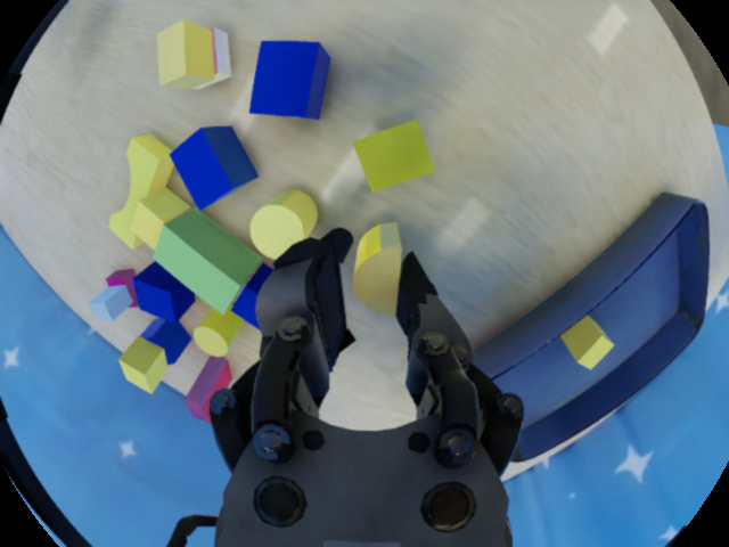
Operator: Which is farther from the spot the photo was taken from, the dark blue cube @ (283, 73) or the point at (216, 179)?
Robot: the point at (216, 179)
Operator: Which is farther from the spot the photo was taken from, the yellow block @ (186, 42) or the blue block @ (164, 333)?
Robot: the blue block
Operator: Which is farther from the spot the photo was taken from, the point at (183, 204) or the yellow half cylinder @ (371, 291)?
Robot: the point at (183, 204)
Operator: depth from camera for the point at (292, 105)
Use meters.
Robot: 0.104 m
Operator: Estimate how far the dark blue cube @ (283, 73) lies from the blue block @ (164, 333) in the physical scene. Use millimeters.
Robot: 208 mm
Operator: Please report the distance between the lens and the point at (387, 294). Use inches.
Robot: 4.8 in
